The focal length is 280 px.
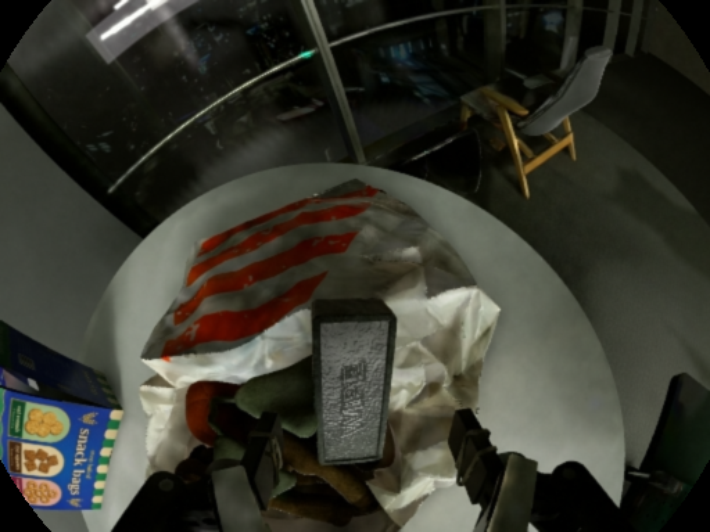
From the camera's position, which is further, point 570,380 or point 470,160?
point 470,160

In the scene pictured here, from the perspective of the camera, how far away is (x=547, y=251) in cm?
131.0

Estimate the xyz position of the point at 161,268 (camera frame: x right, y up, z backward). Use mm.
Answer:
(-331, -4, -397)

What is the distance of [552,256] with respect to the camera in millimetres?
1286

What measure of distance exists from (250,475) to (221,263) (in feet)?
0.695

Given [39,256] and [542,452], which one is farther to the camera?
[39,256]

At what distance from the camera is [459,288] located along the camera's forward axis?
0.196m

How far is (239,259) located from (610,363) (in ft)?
5.416

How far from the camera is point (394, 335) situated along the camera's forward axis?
15.6 centimetres

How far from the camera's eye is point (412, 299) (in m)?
0.195

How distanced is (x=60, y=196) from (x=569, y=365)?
1.679m

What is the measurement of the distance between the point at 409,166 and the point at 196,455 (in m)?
1.864

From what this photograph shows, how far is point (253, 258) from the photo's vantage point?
0.750 feet

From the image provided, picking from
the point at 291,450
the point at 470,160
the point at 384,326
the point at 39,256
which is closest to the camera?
the point at 384,326

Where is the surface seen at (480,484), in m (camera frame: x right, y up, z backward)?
(0.043, -0.074, -0.067)

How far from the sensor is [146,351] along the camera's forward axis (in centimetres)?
17.4

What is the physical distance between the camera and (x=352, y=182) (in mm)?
363
